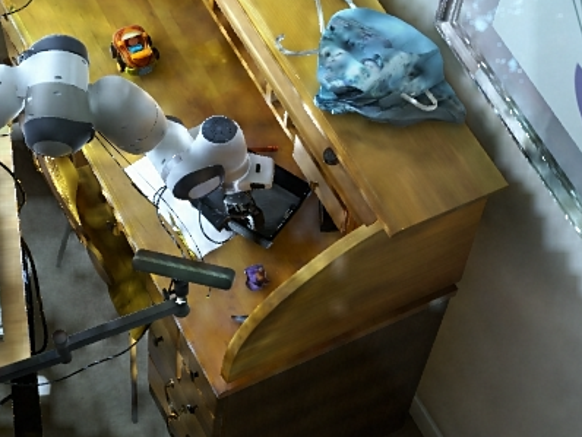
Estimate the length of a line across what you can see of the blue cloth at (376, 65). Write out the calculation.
True size ≈ 24.5 cm
Opposite edges: (319, 54), (445, 80)
Size in pixels = √((445 − 319)² + (80 − 54)²) = 129 px
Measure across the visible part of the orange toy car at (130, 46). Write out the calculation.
True size ≈ 12.0 cm
Opposite edges: (121, 27), (144, 73)
Size in pixels = √((144 − 121)² + (73 − 27)²) = 51 px
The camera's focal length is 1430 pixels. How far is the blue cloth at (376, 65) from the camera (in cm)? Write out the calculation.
Distance from the camera = focal length × true size ÷ size in pixels = 1430 × 24.5 ÷ 129 = 271.6 cm
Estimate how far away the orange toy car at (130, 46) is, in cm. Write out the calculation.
Distance from the camera = focal length × true size ÷ size in pixels = 1430 × 12.0 ÷ 51 = 336.5 cm
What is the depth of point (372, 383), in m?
3.295
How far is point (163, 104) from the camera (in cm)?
322.6
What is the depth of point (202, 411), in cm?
314.2
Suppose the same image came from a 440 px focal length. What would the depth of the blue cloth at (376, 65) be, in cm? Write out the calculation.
Distance from the camera = focal length × true size ÷ size in pixels = 440 × 24.5 ÷ 129 = 83.6 cm
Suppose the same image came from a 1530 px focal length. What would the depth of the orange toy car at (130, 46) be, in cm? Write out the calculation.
Distance from the camera = focal length × true size ÷ size in pixels = 1530 × 12.0 ÷ 51 = 360.0 cm
